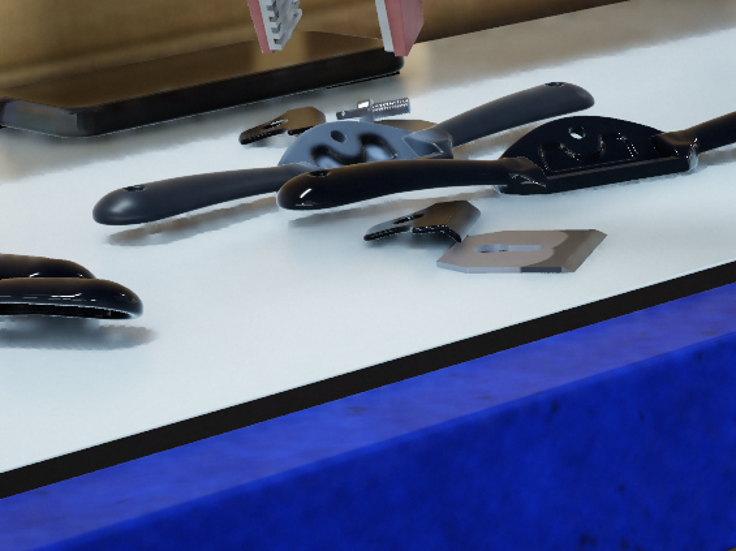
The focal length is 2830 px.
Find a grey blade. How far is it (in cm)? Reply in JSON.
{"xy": [555, 258], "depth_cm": 77.8}
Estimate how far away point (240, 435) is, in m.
0.66
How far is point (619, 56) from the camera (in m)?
1.11
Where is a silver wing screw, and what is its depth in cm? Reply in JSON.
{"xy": [369, 111], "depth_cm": 100.1}
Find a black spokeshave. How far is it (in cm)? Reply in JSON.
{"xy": [145, 198], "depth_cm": 84.8}
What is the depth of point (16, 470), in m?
0.63
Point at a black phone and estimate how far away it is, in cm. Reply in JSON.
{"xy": [266, 76], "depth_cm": 106.6}
